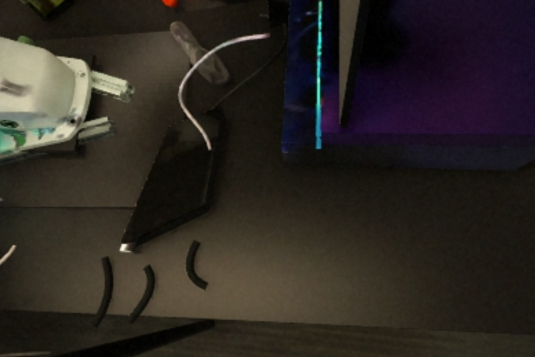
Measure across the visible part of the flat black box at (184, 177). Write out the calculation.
Physical span ≈ 20.4 cm
Edge pixels: (160, 235), (214, 107)
Apparent span = √((214 − 160)² + (235 − 107)²) = 139 px
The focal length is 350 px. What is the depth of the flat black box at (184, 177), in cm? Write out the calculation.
Distance = focal length × physical span / apparent span = 350 × 20.4 / 139 = 51.4 cm
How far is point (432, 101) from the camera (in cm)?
40.0
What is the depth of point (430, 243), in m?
0.46
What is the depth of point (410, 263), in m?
0.45
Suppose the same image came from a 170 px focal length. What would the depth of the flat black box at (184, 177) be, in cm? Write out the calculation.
Distance = focal length × physical span / apparent span = 170 × 20.4 / 139 = 24.9 cm
